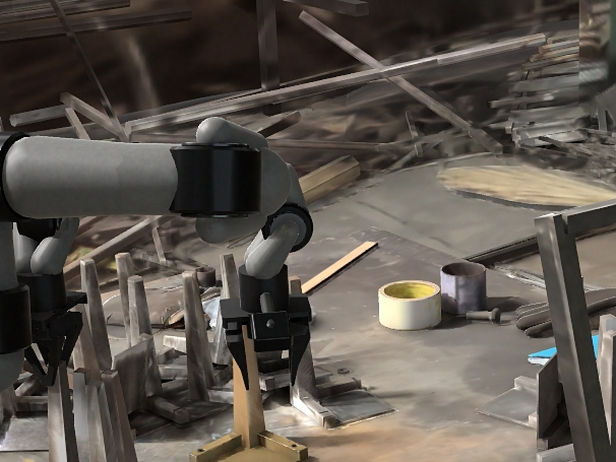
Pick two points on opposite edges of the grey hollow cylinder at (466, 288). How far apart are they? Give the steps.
True size ≈ 7.7 cm
Edges: (441, 288), (486, 288)
Size in pixels = 486 − 441 = 45 px
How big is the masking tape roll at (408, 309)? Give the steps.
True size ≈ 10.1 cm
Edges: (379, 305), (440, 305)
Size in pixels = 440 − 379 = 61 px
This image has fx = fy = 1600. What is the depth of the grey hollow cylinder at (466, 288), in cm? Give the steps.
Distance from the camera = focal length × true size ÷ size in pixels = 1600 × 7.7 ÷ 45 = 273.8 cm
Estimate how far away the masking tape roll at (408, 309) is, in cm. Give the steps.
Distance from the camera = focal length × true size ÷ size in pixels = 1600 × 10.1 ÷ 61 = 264.9 cm
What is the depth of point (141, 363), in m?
2.295
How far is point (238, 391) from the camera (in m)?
2.200
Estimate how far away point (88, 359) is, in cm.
228.0
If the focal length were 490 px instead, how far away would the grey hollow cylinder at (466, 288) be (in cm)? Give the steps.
Distance from the camera = focal length × true size ÷ size in pixels = 490 × 7.7 ÷ 45 = 83.8 cm
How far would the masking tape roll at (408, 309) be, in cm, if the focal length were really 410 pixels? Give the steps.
Distance from the camera = focal length × true size ÷ size in pixels = 410 × 10.1 ÷ 61 = 67.9 cm
